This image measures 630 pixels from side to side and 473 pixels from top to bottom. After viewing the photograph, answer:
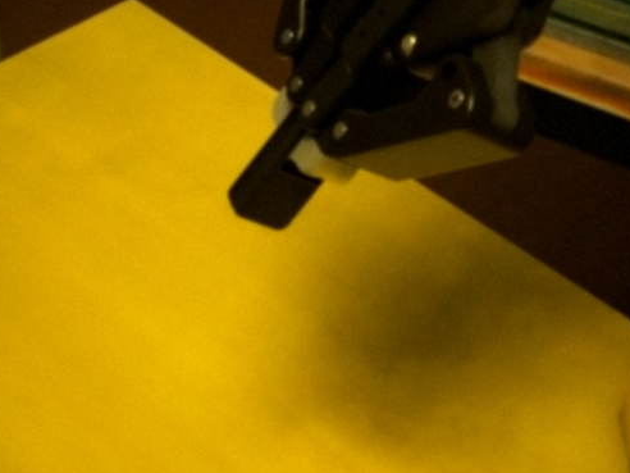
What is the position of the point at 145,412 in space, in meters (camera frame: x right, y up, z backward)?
(-0.064, -0.066, -0.693)

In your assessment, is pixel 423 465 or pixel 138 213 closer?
pixel 423 465

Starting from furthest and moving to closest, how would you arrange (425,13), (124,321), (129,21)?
(129,21) > (124,321) > (425,13)

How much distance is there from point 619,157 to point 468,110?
2.589 ft

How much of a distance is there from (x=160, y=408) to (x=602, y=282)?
170.9 centimetres

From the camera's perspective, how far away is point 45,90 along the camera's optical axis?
843mm

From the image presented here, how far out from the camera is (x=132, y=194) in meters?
0.789

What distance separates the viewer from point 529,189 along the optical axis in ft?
8.178

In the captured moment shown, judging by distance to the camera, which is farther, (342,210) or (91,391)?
(342,210)

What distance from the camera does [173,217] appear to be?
0.778 meters

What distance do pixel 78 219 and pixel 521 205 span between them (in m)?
1.732

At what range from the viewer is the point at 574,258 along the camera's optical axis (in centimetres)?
238.5

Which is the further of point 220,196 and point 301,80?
point 220,196

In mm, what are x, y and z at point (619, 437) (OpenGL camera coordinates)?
(115, -76, -688)

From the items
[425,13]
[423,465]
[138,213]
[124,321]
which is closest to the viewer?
[425,13]

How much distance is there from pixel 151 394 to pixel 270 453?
2.15 inches

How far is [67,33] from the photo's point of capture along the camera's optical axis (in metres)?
0.877

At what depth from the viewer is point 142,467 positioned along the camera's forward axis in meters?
0.672

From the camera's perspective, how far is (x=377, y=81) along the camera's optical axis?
1.777ft

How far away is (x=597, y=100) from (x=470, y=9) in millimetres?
749

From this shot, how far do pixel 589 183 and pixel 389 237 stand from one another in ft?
5.796

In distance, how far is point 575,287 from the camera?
75.0cm

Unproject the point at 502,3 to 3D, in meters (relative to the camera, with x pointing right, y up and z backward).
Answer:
(0.052, 0.064, -0.504)
